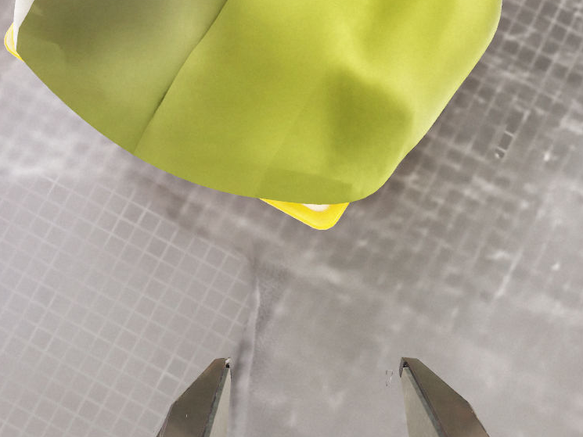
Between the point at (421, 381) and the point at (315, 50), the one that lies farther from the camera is the point at (315, 50).
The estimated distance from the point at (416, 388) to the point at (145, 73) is 14.0 cm.
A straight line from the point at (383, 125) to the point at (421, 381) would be 10.8 cm long.
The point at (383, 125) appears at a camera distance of 17.9 cm.
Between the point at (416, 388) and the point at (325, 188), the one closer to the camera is the point at (416, 388).
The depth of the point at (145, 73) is 17.0 cm.
